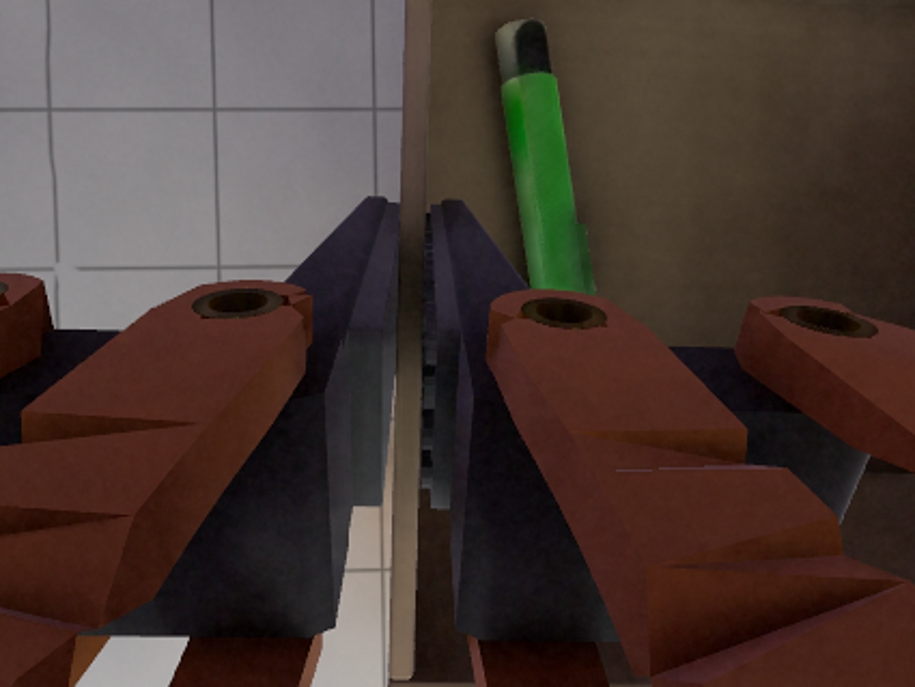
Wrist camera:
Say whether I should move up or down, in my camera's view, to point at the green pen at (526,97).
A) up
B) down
A)
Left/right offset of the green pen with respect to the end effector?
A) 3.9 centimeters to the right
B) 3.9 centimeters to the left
A)
